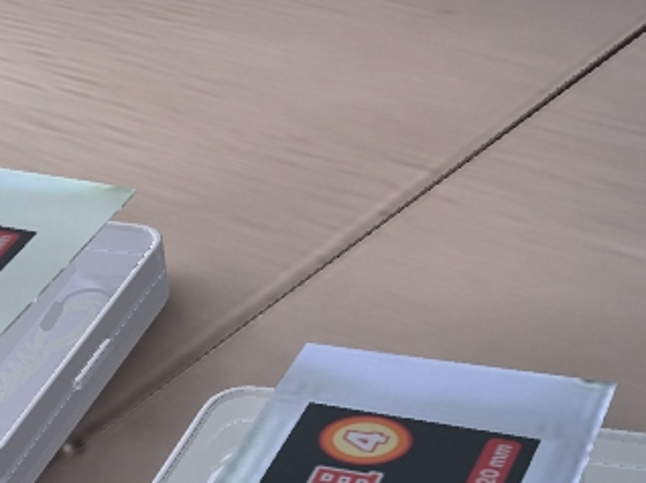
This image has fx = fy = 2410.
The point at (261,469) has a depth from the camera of 295 mm.
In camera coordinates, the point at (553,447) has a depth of 299 mm.
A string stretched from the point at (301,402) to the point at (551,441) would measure 32 mm.
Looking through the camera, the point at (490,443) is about 299 mm away.
